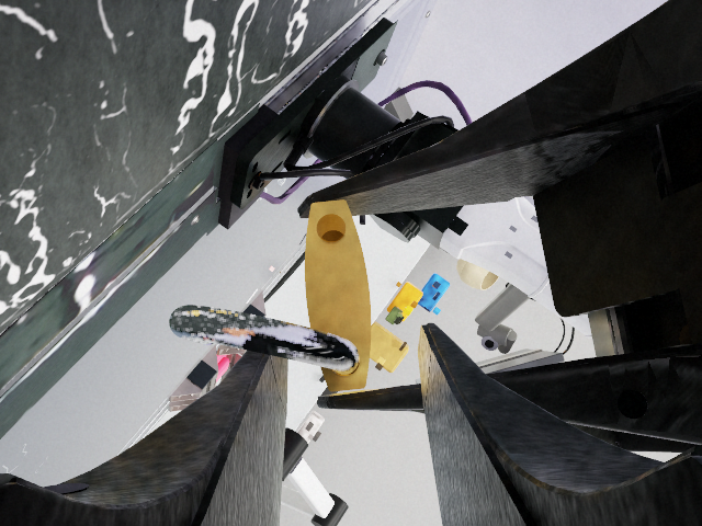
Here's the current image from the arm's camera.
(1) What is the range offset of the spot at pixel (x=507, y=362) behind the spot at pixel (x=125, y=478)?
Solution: About 1052 mm.
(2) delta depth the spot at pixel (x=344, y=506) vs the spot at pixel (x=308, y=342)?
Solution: The spot at pixel (x=344, y=506) sits 1127 mm further back.
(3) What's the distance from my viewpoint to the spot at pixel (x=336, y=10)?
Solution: 487 mm from the camera.
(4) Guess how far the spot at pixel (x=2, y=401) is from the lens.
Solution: It's about 407 mm away.
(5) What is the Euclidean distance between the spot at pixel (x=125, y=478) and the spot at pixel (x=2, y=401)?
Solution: Straight line: 388 mm.
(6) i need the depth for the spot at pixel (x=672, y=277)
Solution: About 165 mm.
